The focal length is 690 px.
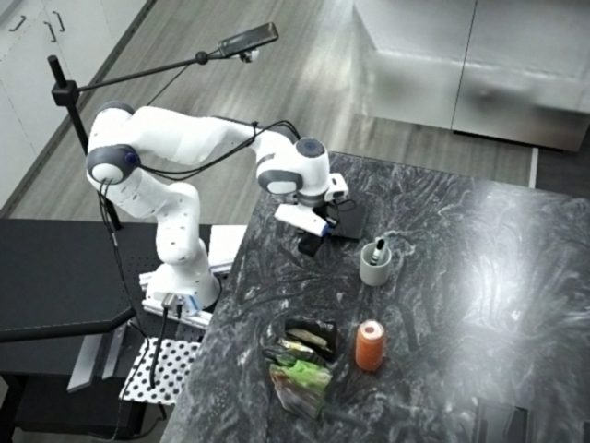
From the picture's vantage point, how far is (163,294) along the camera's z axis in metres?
2.05

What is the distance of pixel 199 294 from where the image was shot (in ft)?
6.64

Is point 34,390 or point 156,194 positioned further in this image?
point 34,390

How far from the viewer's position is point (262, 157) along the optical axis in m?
1.69

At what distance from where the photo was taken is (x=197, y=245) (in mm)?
1822

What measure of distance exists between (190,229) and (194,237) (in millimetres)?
25

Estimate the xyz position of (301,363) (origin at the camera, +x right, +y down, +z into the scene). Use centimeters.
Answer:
(1.6, 31.8, 154.8)

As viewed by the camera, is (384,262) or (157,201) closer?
(157,201)

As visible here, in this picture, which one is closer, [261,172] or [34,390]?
[261,172]

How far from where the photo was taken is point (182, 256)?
5.778 feet

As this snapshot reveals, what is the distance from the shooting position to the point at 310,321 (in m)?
1.69

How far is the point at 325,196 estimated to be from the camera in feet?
5.70

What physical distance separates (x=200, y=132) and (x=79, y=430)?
144.9 cm

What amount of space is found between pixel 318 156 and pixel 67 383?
1.50 metres

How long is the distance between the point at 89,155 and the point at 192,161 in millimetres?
228

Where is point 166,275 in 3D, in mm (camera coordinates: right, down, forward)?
(-380, 159, 2033)

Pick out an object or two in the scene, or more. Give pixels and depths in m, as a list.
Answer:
- black snack bag (317, 340): 1.724 m
- orange can (373, 339): 1.614 m
- white cup (371, 279): 1.865 m

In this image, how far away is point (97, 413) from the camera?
2.48m
